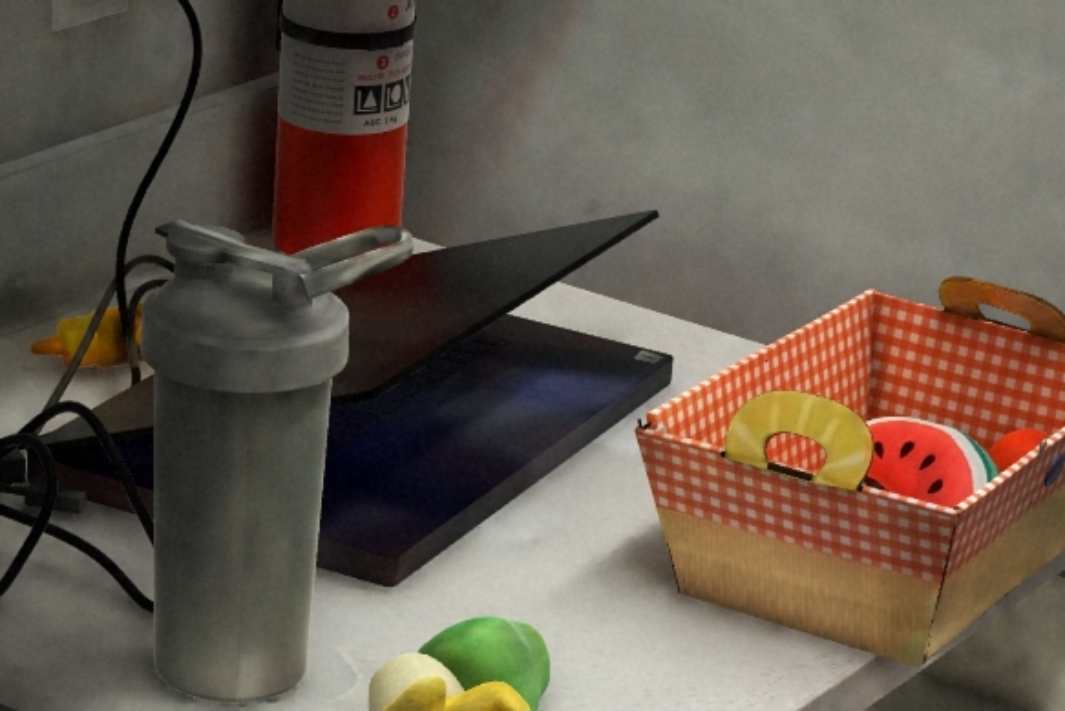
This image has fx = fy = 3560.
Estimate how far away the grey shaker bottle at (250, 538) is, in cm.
171.5
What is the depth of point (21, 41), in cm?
213.1
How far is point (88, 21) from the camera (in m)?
2.174
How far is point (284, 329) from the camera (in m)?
1.657
